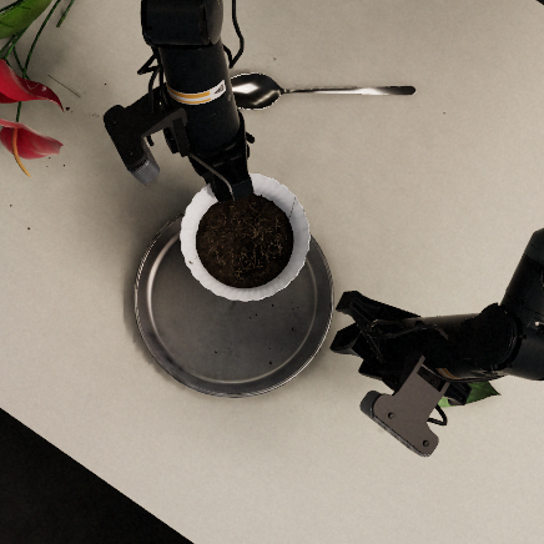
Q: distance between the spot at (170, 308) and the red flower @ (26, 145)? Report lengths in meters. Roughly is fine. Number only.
0.2

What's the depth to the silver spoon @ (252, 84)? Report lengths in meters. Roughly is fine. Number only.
1.9

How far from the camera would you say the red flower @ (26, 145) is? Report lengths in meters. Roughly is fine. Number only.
1.8

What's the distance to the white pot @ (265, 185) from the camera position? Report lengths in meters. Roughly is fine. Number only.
1.8

